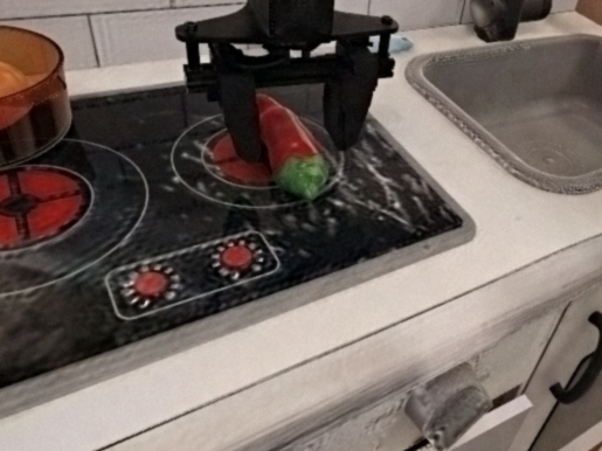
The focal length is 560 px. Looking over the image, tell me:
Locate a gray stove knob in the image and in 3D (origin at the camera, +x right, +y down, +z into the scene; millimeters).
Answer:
[449, 400], at (71, 83, 262)

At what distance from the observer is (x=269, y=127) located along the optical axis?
0.308 m

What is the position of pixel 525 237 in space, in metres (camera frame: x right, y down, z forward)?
(0.119, 0.007, 0.282)

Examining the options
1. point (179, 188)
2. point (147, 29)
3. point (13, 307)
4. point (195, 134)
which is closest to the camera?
point (13, 307)

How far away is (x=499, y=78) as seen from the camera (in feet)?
1.521

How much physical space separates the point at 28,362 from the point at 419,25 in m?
0.382

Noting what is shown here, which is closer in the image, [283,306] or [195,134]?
[283,306]

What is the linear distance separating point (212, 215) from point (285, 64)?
8.1 centimetres

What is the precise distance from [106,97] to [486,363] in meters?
0.268

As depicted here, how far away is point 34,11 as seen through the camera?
1.165 feet

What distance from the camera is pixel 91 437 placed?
8.24 inches

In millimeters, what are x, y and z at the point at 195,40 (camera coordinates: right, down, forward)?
(-41, -77, 240)

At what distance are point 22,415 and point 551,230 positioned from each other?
24.4cm

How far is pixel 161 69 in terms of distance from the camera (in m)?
0.393

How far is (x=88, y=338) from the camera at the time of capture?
0.765 feet

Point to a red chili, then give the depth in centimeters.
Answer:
(278, 133), 29.8 centimeters

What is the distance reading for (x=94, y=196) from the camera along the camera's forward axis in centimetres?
29.1

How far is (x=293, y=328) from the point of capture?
240 mm

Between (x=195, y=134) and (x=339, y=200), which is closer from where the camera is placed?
(x=339, y=200)
